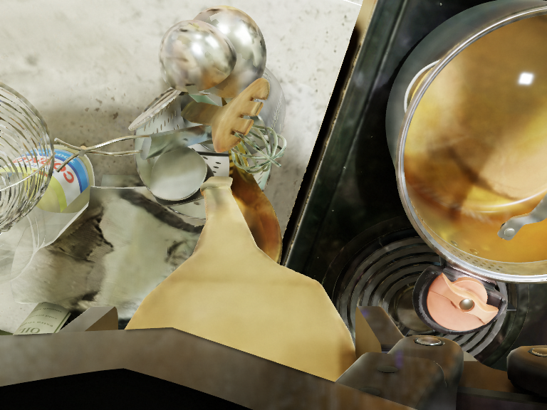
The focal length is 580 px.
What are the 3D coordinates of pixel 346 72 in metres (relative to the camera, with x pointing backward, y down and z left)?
(-0.737, -0.170, -0.093)

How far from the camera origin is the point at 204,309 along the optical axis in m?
0.168

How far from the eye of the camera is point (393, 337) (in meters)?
0.115

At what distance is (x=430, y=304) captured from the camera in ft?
1.646

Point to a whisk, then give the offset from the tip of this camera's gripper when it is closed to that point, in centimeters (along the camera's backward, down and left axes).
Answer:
(268, 162), offset (-29.5, -6.9, -0.5)

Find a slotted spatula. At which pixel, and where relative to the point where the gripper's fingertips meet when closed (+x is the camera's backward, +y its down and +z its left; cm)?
(170,98), offset (-28.0, -11.6, 6.8)

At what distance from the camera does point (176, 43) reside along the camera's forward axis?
411 millimetres

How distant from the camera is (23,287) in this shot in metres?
0.718

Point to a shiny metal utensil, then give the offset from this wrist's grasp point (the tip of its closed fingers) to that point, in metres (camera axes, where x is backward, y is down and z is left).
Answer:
(206, 56), offset (-0.260, -0.142, 0.039)

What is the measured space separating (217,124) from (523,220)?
0.809ft

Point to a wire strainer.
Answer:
(43,186)

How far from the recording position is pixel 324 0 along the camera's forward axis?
0.599m

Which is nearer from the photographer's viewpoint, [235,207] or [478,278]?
[235,207]

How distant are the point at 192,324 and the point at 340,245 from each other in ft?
1.675

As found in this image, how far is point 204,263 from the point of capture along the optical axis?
0.666ft

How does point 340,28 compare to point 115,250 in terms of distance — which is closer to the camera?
point 340,28

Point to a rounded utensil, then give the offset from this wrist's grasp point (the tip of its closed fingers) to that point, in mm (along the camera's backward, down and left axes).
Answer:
(183,164), offset (-360, -72, 71)

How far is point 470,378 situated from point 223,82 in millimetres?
373

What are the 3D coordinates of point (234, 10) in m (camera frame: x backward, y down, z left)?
(-0.447, -0.151, 0.030)

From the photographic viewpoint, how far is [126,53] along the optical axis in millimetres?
636

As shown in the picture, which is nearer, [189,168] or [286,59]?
[189,168]

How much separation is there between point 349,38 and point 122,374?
2.043 feet
